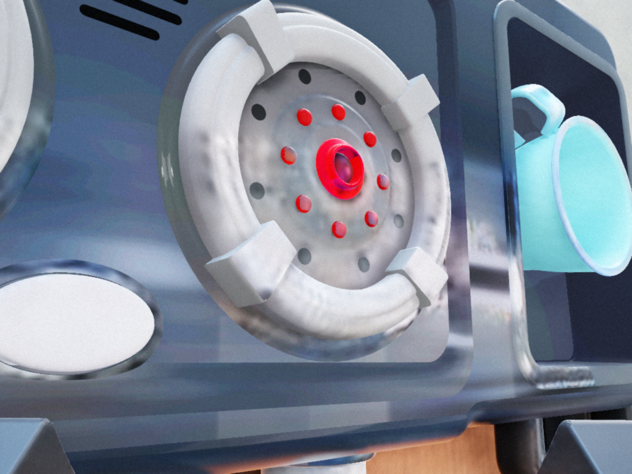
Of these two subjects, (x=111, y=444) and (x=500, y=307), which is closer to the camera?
(x=111, y=444)

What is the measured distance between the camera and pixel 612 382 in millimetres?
215

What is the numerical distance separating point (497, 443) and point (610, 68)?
179 millimetres

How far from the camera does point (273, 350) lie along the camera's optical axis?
0.420 ft

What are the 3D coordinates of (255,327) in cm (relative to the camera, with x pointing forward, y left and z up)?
(12.5, 1.3, -2.0)

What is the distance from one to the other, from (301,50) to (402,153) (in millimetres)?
43

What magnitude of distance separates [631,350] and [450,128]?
0.455ft

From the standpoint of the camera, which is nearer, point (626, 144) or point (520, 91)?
point (520, 91)

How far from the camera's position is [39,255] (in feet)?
0.331

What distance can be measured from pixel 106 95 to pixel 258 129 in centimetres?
3.5

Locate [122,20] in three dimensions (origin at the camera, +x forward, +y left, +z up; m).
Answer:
(0.119, 0.040, 0.045)

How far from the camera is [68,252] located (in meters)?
0.104

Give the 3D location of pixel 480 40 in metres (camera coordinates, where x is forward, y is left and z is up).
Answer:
(0.201, -0.058, 0.069)

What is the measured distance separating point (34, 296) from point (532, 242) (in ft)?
0.564

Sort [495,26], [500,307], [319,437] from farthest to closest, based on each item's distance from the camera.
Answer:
[495,26] → [500,307] → [319,437]

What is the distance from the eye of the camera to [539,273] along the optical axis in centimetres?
25.7

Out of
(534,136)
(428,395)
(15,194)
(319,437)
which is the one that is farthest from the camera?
(534,136)

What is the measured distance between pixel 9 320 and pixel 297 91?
8.4 centimetres

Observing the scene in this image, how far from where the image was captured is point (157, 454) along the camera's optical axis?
0.106m

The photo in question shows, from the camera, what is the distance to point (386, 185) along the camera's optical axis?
154mm

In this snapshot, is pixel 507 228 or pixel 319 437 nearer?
pixel 319 437

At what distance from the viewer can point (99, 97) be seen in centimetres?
11.3

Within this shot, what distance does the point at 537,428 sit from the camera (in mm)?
196
